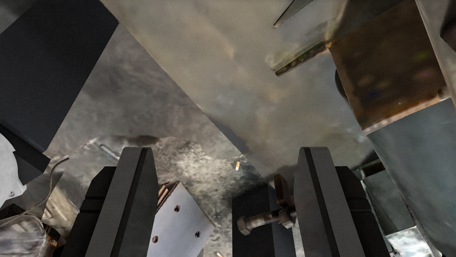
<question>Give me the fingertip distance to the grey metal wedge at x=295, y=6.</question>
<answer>31.2 centimetres.</answer>
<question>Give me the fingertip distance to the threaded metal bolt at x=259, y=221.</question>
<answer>41.6 centimetres.</answer>
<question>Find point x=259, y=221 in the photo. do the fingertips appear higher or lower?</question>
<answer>Higher.</answer>
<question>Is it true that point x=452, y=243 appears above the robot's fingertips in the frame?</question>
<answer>No.</answer>
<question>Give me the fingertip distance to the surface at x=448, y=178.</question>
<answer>30.8 centimetres.</answer>
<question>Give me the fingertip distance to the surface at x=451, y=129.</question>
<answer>26.0 centimetres.</answer>
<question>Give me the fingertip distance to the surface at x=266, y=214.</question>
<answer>41.3 centimetres.</answer>
